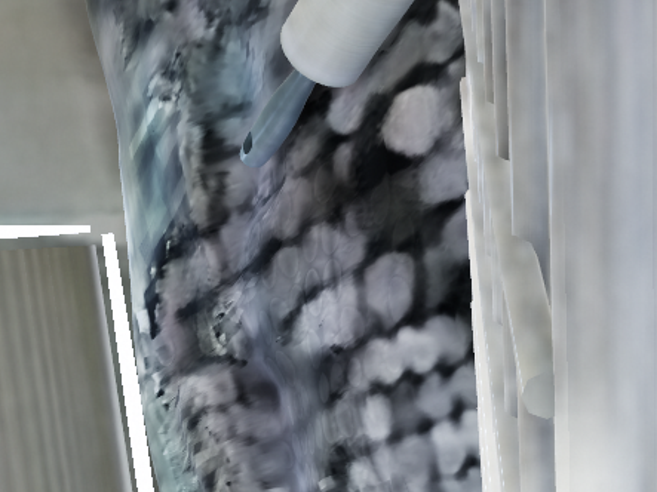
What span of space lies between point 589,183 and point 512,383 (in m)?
0.068

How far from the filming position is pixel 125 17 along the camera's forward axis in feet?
4.199

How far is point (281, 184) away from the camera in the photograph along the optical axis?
1043mm

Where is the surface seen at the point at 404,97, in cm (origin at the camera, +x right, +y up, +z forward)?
(4.7, 9.2, 88.9)

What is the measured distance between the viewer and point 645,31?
0.077m

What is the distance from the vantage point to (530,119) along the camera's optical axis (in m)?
0.109

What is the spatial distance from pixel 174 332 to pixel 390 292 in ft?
1.282

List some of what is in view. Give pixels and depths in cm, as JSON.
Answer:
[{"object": "white cylinder", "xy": [316, 42], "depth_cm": 92.1}, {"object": "wire shelf", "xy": [547, 448], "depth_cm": 11.7}]

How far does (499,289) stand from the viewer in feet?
0.558

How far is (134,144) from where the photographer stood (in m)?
1.307

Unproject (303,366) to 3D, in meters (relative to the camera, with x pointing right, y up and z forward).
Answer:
(-0.017, -0.085, 1.028)

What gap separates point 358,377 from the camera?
36.88 inches

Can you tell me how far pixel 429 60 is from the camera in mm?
862
